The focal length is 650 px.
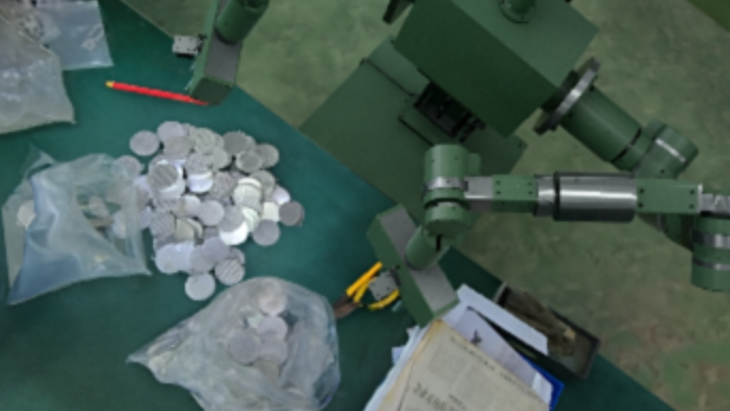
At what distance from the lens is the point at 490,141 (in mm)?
1806

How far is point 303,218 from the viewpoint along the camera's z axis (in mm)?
1083

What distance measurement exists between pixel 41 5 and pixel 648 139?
3.323 feet

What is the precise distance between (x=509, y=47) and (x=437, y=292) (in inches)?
16.15

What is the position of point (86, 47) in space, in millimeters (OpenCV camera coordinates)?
(-433, -251, 1089)

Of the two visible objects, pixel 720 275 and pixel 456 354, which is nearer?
pixel 720 275

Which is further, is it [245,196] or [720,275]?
[245,196]

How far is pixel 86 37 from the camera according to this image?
1.093 metres

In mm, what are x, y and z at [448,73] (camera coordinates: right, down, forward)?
(149, -234, 1136)

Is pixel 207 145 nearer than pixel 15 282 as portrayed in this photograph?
No

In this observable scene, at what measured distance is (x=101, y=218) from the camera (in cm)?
101.1

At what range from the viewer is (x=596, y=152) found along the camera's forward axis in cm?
109.5

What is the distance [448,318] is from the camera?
39.03 inches

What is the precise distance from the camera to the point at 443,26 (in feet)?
3.446

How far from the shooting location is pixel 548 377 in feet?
3.310

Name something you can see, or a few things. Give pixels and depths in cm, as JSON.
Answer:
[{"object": "white paper sheets", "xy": [494, 348], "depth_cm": 99.5}]

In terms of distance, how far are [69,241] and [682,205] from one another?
0.797 metres

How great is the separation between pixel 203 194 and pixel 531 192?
21.33 inches
